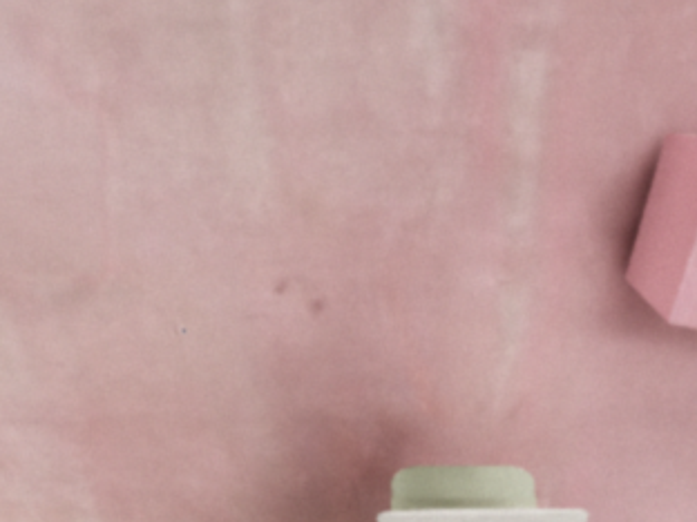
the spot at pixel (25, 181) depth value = 30 cm
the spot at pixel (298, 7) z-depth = 25 cm
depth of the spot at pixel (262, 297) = 29 cm
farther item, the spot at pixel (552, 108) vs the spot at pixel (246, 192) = The spot at pixel (246, 192)
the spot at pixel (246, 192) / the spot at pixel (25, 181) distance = 10 cm
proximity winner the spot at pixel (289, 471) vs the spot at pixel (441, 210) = The spot at pixel (441, 210)
